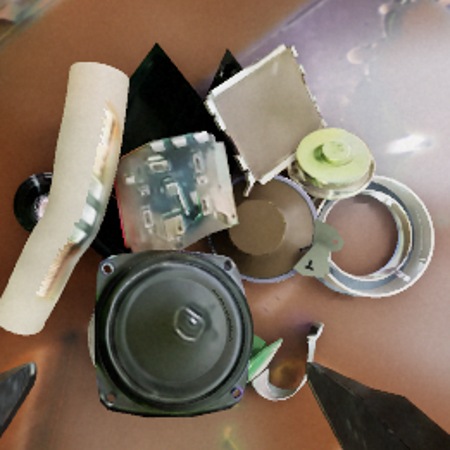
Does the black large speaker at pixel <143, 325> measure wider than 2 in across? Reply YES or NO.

YES

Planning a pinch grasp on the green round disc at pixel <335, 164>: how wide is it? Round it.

In reality, the green round disc at pixel <335, 164> is 2 in wide.

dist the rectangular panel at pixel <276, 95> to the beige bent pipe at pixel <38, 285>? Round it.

The vector from the rectangular panel at pixel <276, 95> to the beige bent pipe at pixel <38, 285> has a length of 7 in.

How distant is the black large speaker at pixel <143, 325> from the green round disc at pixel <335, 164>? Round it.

The distance of the green round disc at pixel <335, 164> from the black large speaker at pixel <143, 325> is about 6 in.

